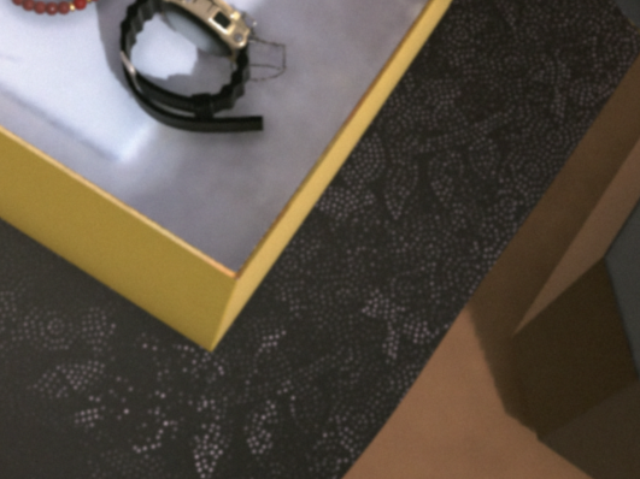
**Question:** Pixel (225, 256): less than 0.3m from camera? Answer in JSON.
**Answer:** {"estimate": false}

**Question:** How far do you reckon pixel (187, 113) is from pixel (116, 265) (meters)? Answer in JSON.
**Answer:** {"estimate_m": 0.107}

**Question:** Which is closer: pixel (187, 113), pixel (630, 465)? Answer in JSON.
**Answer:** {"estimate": "pixel (187, 113)"}

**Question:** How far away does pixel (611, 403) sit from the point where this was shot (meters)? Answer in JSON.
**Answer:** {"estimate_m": 0.909}

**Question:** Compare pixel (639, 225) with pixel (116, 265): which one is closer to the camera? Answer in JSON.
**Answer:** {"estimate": "pixel (116, 265)"}

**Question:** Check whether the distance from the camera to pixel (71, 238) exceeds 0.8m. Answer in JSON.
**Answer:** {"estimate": false}

